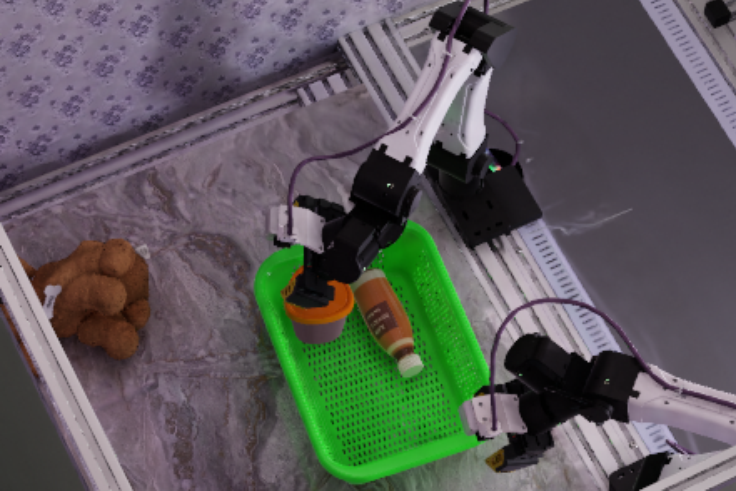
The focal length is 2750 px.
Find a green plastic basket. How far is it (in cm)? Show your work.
Position in the image: (327, 448)
Endpoints: (287, 383), (465, 314)
Size in pixels = √((465 - 287)² + (383 - 314)²) = 191 px
True size ≈ 26.8 cm
Distance = focal length · true size / size in pixels = 2750 · 26.8 / 191 = 385.9 cm
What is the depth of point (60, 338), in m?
3.883
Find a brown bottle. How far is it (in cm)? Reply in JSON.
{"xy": [371, 303], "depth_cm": 387.9}
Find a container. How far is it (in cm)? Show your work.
Position in the image: (304, 336)
Endpoints: (294, 332), (341, 329)
Size in pixels = √((341 - 294)² + (332 - 329)²) = 47 px
True size ≈ 6.7 cm
Distance = focal length · true size / size in pixels = 2750 · 6.7 / 47 = 392.0 cm
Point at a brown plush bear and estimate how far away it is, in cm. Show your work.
Position in the image: (65, 288)
Endpoints: (83, 240), (83, 343)
Size in pixels = 343 - 240 = 103 px
True size ≈ 14.4 cm
Distance = focal length · true size / size in pixels = 2750 · 14.4 / 103 = 384.5 cm
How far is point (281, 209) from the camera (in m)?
3.689
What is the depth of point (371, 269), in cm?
390.4
